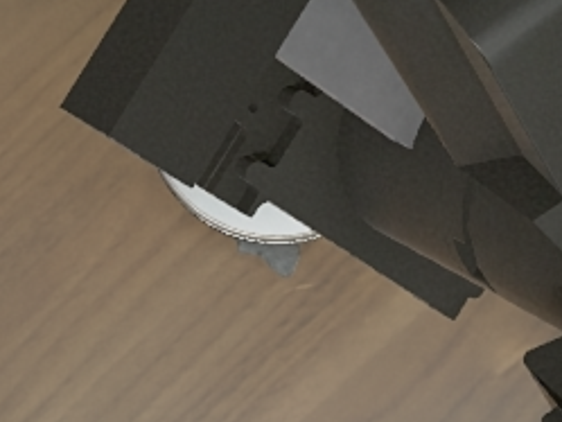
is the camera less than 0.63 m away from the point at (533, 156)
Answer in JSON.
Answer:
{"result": true}
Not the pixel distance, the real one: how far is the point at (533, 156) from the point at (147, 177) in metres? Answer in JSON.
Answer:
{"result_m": 0.294}
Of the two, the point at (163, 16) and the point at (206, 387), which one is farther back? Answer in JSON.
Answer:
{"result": "point at (206, 387)"}
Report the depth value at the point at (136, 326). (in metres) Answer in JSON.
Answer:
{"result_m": 0.685}
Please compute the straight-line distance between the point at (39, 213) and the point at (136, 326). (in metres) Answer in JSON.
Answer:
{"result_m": 0.048}
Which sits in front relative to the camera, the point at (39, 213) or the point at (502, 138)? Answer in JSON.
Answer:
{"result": "point at (502, 138)"}
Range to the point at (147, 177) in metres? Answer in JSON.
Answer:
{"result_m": 0.686}
